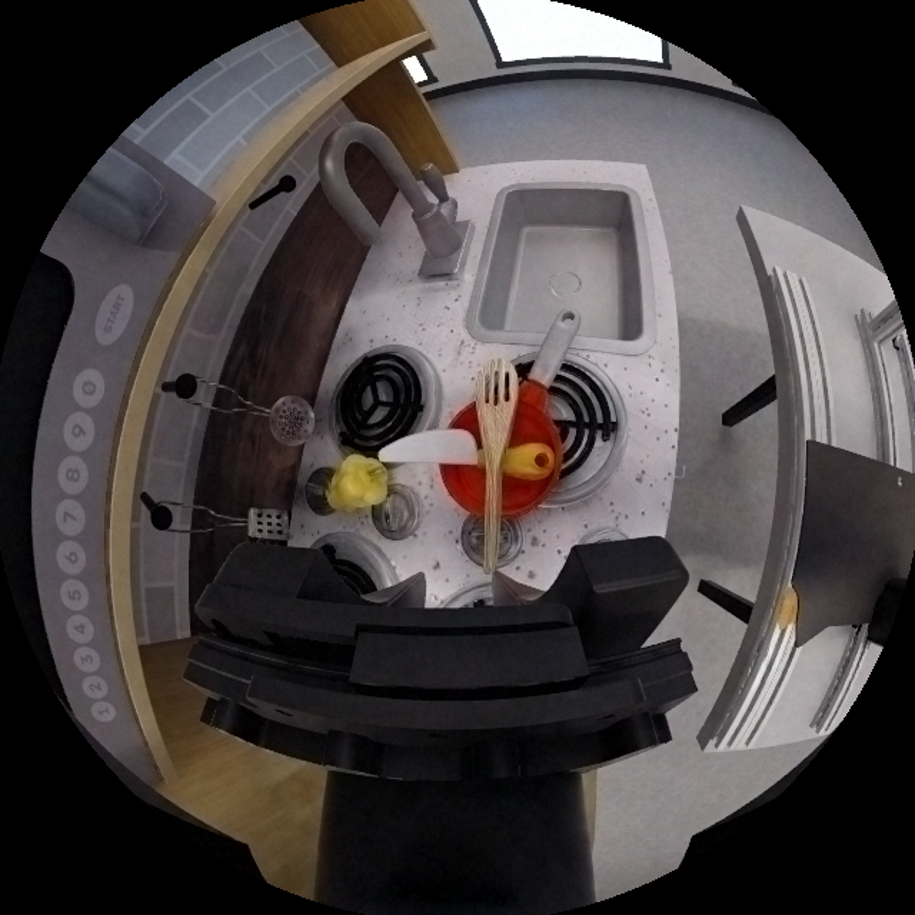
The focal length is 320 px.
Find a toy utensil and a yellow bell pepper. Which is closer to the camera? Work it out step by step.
Toy utensil: pixel (421, 442), depth ≈ 23.9 cm
Yellow bell pepper: pixel (363, 476), depth ≈ 26.5 cm
Depths: 23.9 < 26.5
Closer: toy utensil
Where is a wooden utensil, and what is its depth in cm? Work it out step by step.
Pixel: (491, 416)
Edge pixels: (497, 357), (497, 551)
Apparent span = 551 − 357 = 194 px
Actual span ≈ 14.0 cm
Depth = focal length × actual span ÷ apparent span = 320 × 14.0 ÷ 194 = 23.1 cm
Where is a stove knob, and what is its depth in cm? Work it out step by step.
Pixel: (396, 508)
Edge pixels: (392, 493), (392, 531)
Apparent span = 531 − 493 = 38 px
Actual span ≈ 3.4 cm
Depth = focal length × actual span ÷ apparent span = 320 × 3.4 ÷ 38 = 28.6 cm
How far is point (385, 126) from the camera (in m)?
0.272
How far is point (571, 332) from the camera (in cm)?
20.6
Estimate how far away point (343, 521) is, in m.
0.318
